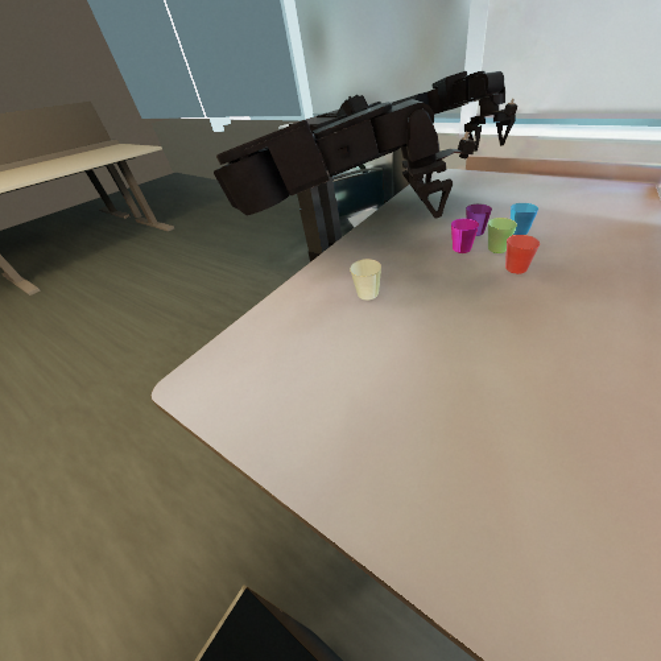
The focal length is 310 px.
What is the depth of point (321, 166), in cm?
53.5
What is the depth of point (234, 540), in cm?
100.9
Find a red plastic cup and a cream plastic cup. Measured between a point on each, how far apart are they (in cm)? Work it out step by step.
Red plastic cup: at (513, 257), depth ~ 76.9 cm
Cream plastic cup: at (371, 272), depth ~ 77.9 cm
Difference in the image plane ~ 35.9 cm
Depth difference = 77.9 - 76.9 = 1.0 cm
Total distance = sqrt(difference in the image plane**2 + depth difference**2) = sqrt(35.9**2 + 1.0**2) = 35.9 cm
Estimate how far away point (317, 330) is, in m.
0.698
